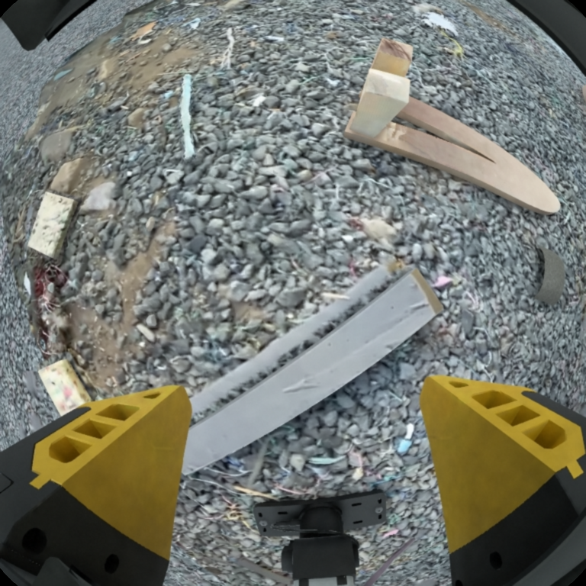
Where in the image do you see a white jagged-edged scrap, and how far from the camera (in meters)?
(435, 23), 0.375 meters

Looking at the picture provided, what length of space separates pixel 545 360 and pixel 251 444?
50.6 centimetres

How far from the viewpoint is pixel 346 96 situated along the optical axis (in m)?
0.380

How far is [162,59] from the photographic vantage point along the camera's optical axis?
0.417 metres

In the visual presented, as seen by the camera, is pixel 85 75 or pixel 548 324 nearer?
pixel 548 324

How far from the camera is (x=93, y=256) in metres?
0.385

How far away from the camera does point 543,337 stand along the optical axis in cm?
33.6

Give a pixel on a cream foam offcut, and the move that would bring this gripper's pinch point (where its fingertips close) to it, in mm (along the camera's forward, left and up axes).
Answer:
(54, 222), offset (289, 459, 171)

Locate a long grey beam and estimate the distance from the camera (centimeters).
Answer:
(374, 333), 31.8 centimeters

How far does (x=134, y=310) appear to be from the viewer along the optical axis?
14.60 inches

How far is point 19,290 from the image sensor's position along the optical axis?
1.300 feet

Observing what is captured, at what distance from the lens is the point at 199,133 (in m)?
0.389

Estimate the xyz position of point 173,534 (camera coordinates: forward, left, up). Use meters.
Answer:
(0.345, 0.224, -0.452)

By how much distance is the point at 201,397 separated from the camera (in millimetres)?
357

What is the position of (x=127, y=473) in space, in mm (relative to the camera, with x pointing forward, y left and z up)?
(51, 42, -46)

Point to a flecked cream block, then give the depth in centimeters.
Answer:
(75, 395), 34.7 centimeters

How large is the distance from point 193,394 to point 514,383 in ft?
1.649

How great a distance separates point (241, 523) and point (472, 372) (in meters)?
0.439

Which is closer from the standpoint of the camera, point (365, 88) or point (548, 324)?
point (365, 88)

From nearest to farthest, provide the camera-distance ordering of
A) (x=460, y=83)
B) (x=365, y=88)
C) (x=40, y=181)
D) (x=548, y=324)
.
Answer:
(x=365, y=88) → (x=548, y=324) → (x=460, y=83) → (x=40, y=181)

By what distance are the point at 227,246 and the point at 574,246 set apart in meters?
0.645
